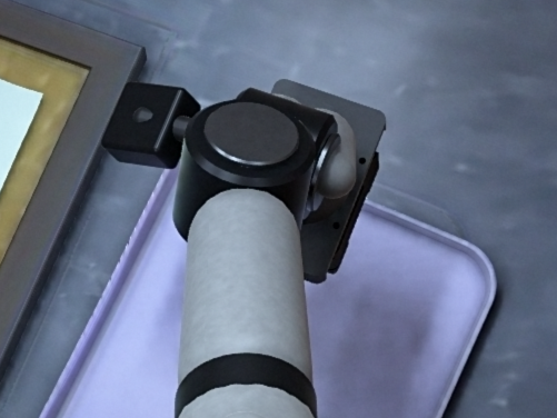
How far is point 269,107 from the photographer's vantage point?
56.69 inches

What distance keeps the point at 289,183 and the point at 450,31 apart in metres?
0.46

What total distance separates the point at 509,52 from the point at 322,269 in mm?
317

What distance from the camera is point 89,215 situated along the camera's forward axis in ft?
5.95

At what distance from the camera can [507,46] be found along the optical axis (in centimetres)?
184.7

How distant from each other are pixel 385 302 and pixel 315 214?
0.21 metres

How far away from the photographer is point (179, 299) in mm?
1786

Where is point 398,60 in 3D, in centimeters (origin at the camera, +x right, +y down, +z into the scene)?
(7.5, -9.3, 184.6)

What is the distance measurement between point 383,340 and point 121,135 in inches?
9.91

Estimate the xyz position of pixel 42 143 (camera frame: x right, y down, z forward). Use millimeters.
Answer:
(-145, -40, 1815)

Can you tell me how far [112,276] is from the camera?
1778mm

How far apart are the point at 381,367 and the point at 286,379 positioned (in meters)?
0.47

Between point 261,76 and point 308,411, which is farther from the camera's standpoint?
point 261,76

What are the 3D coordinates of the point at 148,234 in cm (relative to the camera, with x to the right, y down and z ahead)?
(-7.9, 1.5, 180.0)

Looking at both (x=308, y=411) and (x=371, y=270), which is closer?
(x=308, y=411)

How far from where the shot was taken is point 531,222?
1803 mm

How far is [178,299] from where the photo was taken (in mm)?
1786

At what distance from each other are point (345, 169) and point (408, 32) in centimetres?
37.9

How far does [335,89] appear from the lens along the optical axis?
1.84m

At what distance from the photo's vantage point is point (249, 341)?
1.32 metres
